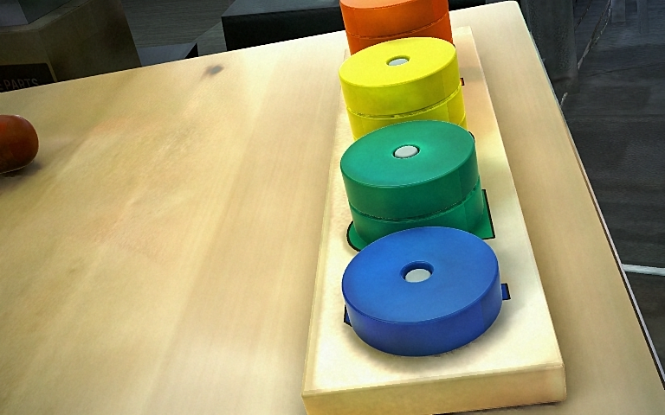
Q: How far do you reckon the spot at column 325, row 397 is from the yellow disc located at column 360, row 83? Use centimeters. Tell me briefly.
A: About 10.0 cm, straight-line.
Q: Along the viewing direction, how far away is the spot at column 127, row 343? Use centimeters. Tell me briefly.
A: Around 21.9 cm.
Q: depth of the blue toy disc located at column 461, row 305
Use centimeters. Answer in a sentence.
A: The camera is 16.8 cm from the blue toy disc located at column 461, row 305.
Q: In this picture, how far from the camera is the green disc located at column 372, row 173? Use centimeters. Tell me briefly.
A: Estimated at 20.5 cm.
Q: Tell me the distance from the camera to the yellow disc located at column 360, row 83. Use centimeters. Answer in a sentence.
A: Its depth is about 23.1 cm.
